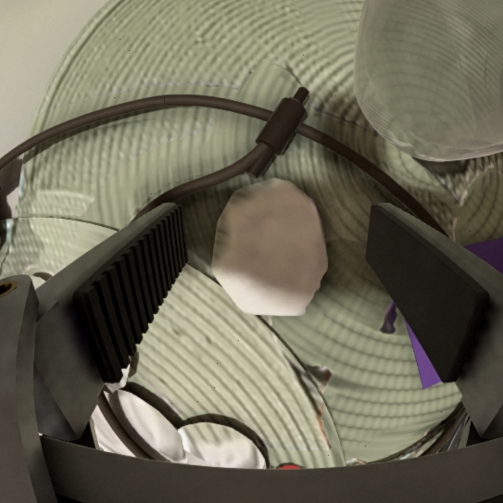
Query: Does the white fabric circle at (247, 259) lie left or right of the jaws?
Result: left
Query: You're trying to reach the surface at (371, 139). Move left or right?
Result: right
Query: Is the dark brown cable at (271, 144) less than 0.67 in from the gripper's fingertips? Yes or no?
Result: no
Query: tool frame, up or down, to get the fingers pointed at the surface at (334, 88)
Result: up
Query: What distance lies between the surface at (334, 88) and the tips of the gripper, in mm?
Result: 76 mm
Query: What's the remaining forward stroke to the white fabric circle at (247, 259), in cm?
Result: 0.5 cm
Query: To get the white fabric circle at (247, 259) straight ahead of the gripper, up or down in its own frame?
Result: down
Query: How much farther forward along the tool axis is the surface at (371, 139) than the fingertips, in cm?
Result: 3.2 cm
